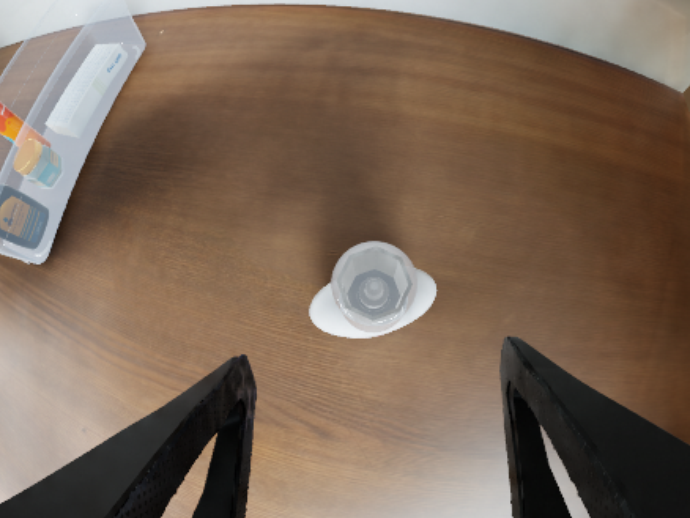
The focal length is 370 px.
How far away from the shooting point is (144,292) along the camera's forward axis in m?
0.28

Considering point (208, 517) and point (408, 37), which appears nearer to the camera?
point (208, 517)

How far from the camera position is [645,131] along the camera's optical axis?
0.936ft

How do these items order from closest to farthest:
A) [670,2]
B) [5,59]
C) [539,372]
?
[539,372], [670,2], [5,59]

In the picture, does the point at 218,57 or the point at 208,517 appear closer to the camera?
the point at 208,517

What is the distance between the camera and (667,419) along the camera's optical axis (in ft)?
0.72

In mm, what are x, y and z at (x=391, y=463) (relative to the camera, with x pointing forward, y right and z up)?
(239, 32, -151)

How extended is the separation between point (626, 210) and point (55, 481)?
0.39 metres

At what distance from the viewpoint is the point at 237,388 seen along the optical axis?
0.08 metres

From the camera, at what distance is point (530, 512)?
65 millimetres

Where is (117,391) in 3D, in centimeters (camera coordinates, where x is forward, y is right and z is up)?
(26.3, -19.7, -11.8)

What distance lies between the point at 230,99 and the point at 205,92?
34 mm

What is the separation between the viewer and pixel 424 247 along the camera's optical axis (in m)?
0.28

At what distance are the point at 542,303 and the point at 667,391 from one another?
0.17 meters

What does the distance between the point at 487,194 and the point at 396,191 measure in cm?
7.6

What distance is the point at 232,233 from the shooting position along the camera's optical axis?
28.8 centimetres

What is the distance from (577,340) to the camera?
24.8 cm
